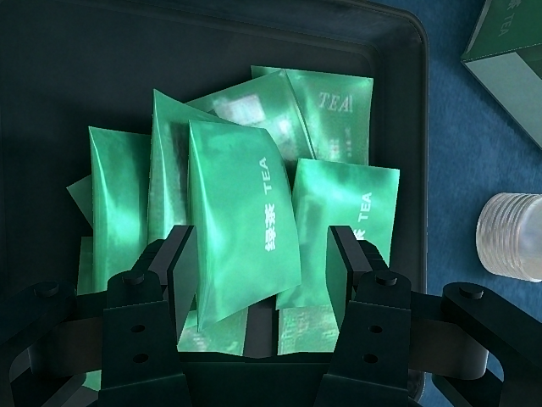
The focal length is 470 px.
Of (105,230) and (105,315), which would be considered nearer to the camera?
(105,315)

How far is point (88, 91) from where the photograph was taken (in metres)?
0.239

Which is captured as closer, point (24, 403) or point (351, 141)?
point (24, 403)

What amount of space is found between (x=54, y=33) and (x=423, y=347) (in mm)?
217

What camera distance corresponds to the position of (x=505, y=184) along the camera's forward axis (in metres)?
0.431

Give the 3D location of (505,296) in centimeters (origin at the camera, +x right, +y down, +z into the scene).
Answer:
(21.8, 8.6, 44.1)

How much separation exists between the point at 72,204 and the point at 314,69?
172 millimetres

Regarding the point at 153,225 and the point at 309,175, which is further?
the point at 309,175

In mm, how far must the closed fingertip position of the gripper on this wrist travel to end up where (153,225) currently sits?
69

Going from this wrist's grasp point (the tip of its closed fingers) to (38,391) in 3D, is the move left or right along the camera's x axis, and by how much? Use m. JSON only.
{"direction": "left", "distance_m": 0.048}

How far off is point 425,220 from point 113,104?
212mm

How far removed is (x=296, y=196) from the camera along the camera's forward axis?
281 millimetres

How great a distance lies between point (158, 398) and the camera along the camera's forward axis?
0.211 ft

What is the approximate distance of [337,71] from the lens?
320 mm

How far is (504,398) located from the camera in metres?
0.092

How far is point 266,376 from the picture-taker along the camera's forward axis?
82mm

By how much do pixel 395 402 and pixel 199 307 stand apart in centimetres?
15.8

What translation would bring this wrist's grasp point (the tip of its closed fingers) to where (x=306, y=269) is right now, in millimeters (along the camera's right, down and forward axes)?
(25, 23, 140)

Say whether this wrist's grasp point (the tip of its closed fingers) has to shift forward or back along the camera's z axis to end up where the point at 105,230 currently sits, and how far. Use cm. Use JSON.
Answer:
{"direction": "forward", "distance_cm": 4.0}

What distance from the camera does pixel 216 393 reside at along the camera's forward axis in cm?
7.8

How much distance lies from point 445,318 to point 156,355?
0.066 m

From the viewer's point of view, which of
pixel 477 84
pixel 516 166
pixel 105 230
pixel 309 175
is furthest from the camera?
pixel 516 166

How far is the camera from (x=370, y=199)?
1.021 ft

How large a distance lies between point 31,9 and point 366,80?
0.205 m

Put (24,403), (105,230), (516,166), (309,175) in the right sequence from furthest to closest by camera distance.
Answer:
(516,166) > (309,175) > (105,230) > (24,403)

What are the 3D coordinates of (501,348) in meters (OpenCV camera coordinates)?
(0.045, 0.028, 0.092)

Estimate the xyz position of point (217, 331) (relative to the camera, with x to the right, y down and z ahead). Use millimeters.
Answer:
(-30, 71, 266)
